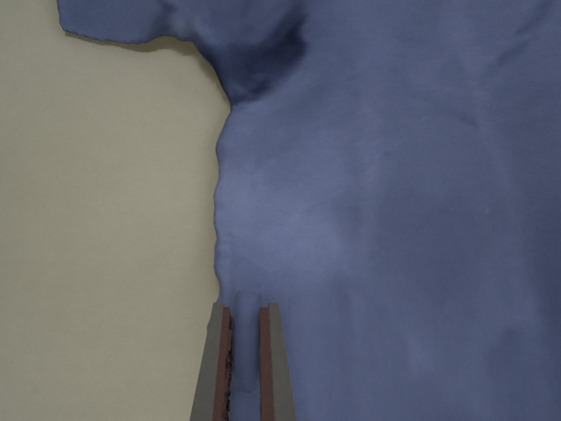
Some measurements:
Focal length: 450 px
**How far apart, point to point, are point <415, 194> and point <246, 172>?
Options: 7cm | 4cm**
7cm

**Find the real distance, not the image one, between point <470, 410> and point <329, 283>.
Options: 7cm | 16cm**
7cm

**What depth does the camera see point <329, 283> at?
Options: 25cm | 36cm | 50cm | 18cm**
18cm

